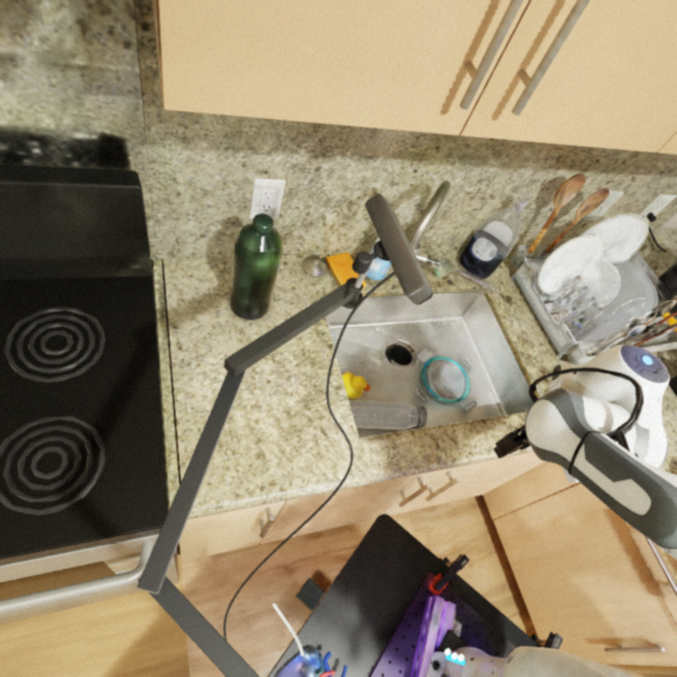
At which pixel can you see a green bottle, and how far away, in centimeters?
[248, 267], 96.2 centimeters

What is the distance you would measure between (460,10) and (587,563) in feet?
4.873

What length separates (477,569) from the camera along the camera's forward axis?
1.795 meters

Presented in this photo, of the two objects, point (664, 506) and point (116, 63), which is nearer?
point (664, 506)

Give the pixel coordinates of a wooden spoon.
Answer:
(588, 205)

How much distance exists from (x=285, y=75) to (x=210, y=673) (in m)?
1.618

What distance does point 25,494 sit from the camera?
0.798 meters

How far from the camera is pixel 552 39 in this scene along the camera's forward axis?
1.881ft

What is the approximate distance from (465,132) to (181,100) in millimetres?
381

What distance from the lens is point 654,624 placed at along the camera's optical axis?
121.2 cm

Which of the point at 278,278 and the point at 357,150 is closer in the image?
the point at 357,150

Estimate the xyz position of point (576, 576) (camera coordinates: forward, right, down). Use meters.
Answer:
(1.444, 0.729, 0.731)

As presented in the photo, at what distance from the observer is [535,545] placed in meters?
1.600

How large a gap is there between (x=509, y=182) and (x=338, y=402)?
721 millimetres

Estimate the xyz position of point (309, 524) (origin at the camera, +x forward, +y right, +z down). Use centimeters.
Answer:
(145.0, -8.8, 57.1)

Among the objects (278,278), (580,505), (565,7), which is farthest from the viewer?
(580,505)

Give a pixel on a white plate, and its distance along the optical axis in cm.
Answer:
(576, 256), 131.3 cm

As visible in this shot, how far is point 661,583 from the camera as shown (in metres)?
1.181

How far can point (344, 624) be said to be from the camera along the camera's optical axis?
932mm

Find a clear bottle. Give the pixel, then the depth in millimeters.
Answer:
[396,415], 1189 millimeters

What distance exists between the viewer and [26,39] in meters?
0.696
